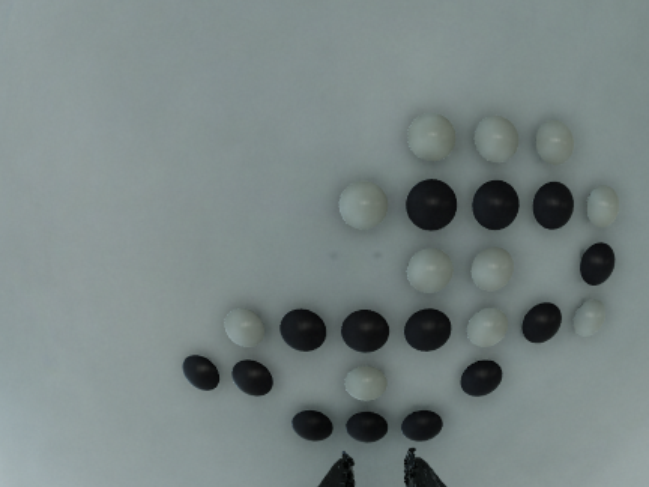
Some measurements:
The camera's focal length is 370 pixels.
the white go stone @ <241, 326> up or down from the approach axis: up
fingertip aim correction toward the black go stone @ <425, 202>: right 2 centimeters and up 9 centimeters
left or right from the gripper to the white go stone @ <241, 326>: left
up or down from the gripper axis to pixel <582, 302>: up
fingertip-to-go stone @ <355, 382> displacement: left 1 centimeter, up 2 centimeters and forward 3 centimeters
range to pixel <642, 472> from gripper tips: 20 centimeters
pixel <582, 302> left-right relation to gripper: right
